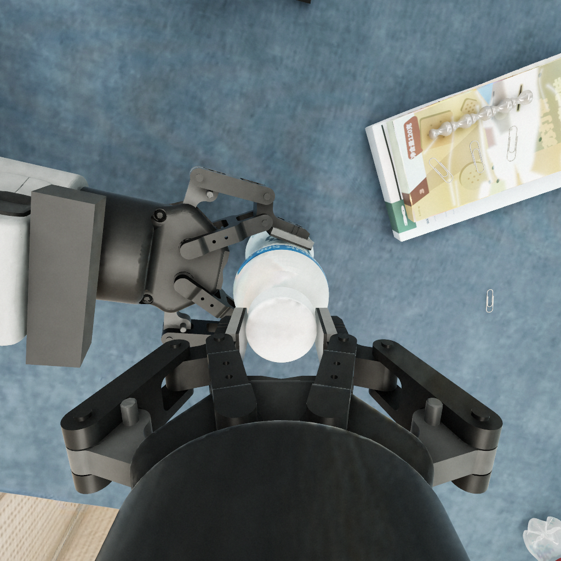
**The spot at pixel x=44, y=6 is how far from the camera, in inches? No need to be exact.**
The z-distance from the camera to the spot at pixel x=44, y=6 is 11in.

**Has the spot at pixel x=338, y=265 got more than 9in of space between it and the camera?**
yep

**Tell me the distance from the camera to the spot at pixel x=136, y=463. Give it in inches. No need to be exact.**
Measured from the camera, the spot at pixel x=136, y=463 is 4in away.

